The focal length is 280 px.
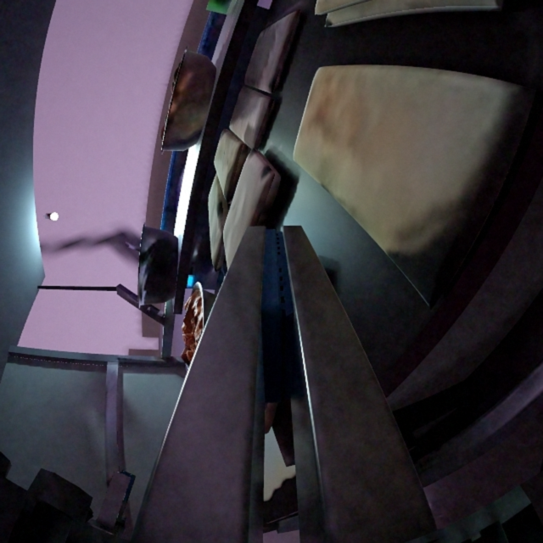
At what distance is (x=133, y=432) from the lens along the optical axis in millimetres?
955

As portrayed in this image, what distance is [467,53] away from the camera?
81 millimetres

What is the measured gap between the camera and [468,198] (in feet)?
0.270

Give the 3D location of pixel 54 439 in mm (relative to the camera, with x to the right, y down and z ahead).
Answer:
(-889, 690, 764)

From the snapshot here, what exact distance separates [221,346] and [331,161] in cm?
15.5

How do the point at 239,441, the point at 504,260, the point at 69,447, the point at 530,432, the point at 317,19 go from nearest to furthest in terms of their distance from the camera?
1. the point at 239,441
2. the point at 504,260
3. the point at 317,19
4. the point at 530,432
5. the point at 69,447

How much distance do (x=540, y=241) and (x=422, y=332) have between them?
176 millimetres

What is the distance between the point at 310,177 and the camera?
0.215m

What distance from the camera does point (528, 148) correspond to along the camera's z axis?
6.7 centimetres

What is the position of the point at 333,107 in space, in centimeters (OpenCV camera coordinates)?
(4.0, -10.7, 15.9)

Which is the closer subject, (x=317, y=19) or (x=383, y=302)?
(x=383, y=302)

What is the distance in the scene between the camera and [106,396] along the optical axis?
3.357ft

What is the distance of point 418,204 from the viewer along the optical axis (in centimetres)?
10.2

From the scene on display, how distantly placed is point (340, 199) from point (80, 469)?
1.263 metres

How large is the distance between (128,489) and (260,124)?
0.543 meters

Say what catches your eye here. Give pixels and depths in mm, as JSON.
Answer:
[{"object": "large dark pot", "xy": [161, 282], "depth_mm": 658}, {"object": "packet", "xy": [355, 133], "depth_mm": 140}]

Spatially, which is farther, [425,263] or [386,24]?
[386,24]

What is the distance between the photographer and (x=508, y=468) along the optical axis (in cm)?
62.8
